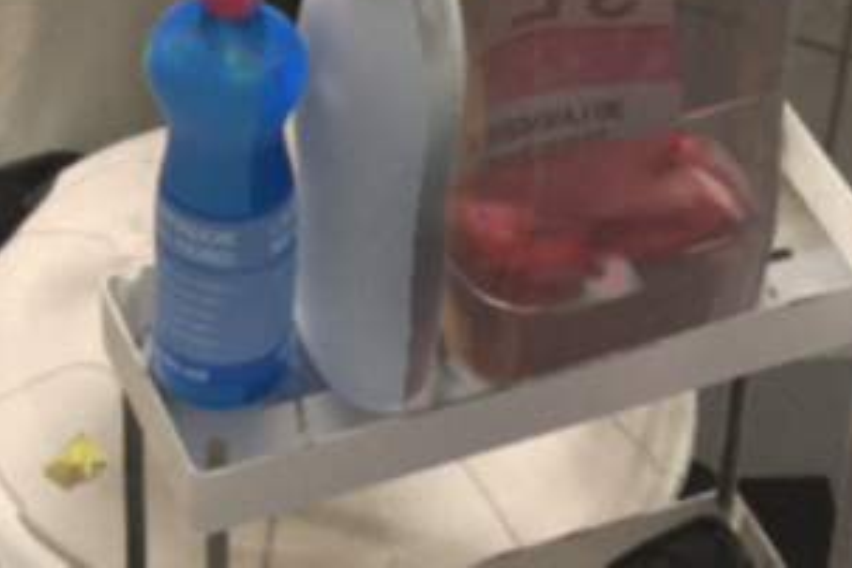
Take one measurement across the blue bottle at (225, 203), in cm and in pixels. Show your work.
True size ≈ 6.0 cm
Endpoints: (155, 203), (297, 203)
Size in pixels = 297 - 155 = 142 px
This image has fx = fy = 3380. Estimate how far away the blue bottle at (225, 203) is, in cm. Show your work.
Distance = focal length · true size / size in pixels = 3380 · 6.0 / 142 = 142.8 cm
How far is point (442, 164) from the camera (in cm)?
139.4
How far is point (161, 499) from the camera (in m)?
1.853
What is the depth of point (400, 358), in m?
1.460
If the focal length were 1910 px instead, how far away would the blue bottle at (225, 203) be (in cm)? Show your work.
Distance = focal length · true size / size in pixels = 1910 · 6.0 / 142 = 80.7 cm
